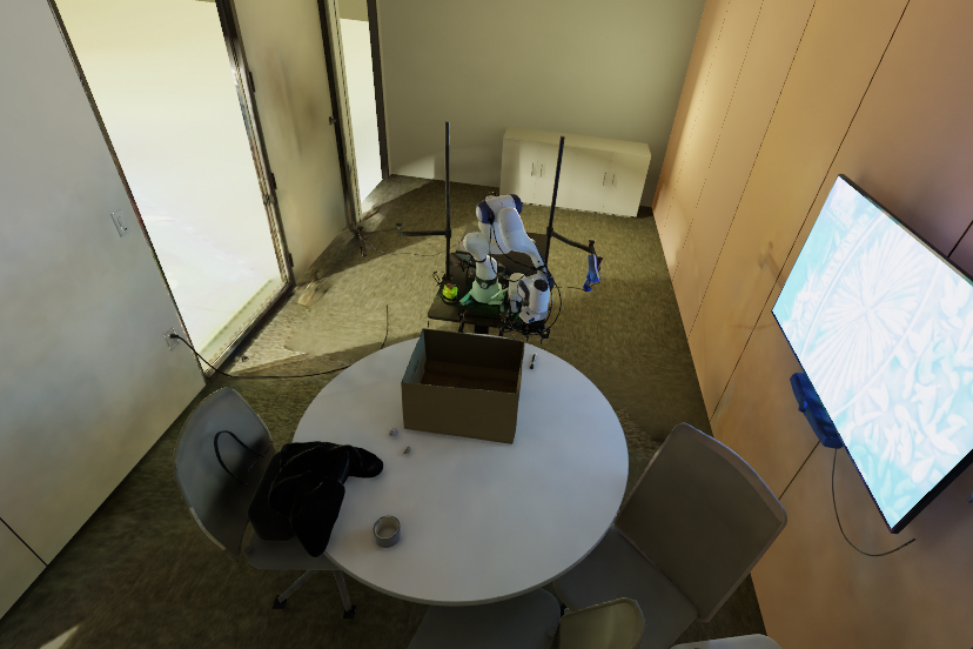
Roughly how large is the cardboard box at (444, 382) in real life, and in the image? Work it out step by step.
Real size ≈ 50.6 cm
Endpoints: (403, 377), (520, 392)
Size in pixels = √((520 - 403)² + (392 - 377)²) = 118 px
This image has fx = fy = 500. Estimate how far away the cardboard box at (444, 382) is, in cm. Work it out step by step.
Distance = focal length × real size / size in pixels = 500 × 50.6 / 118 = 214.4 cm
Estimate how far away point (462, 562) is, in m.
1.667
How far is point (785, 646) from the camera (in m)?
2.117
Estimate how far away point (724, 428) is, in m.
3.051
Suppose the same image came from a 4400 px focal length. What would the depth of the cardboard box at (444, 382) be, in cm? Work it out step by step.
Distance = focal length × real size / size in pixels = 4400 × 50.6 / 118 = 1886.8 cm
